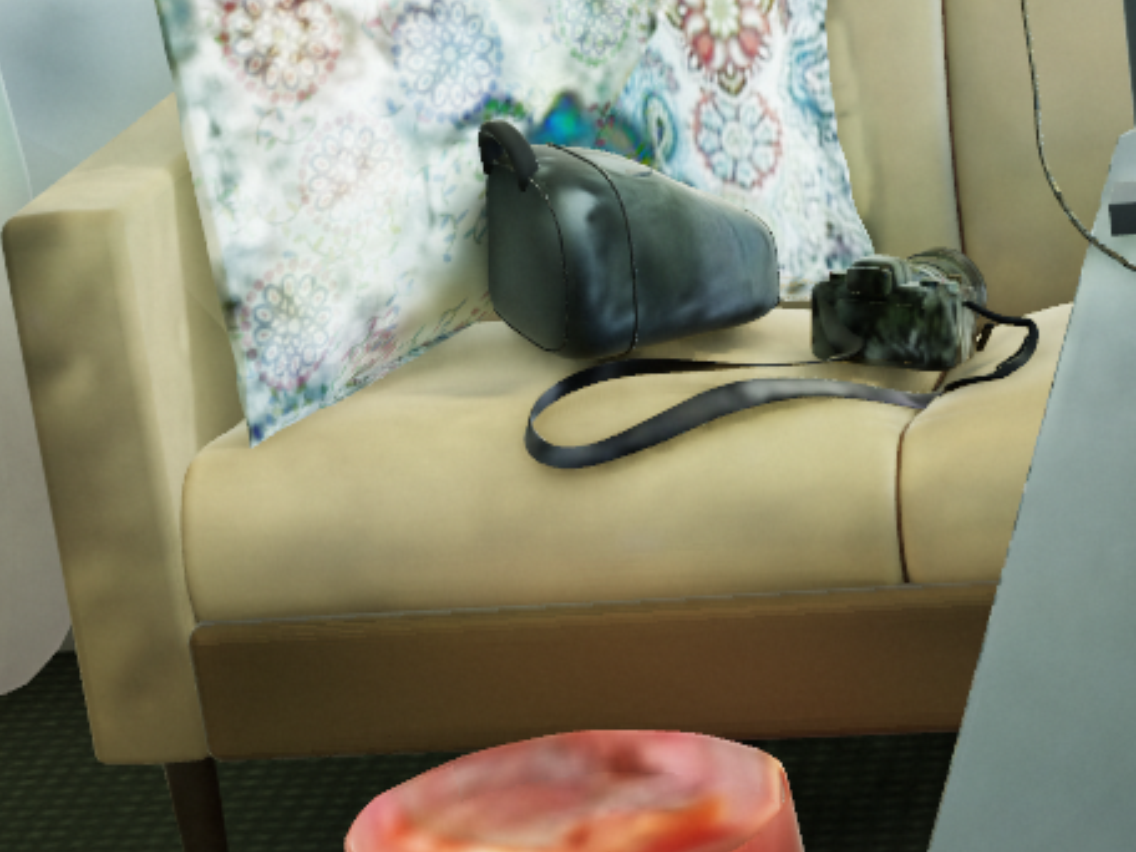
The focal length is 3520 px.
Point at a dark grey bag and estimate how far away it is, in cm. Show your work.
Pixel: (566, 272)
Edges: (488, 225), (769, 312)
Apparent size = √((769 - 488)² + (312 - 225)²) = 294 px
Real size ≈ 24.9 cm
Distance = focal length · real size / apparent size = 3520 · 24.9 / 294 = 298.1 cm
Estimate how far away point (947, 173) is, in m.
3.192
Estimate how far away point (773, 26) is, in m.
3.155
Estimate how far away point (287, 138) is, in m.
2.931
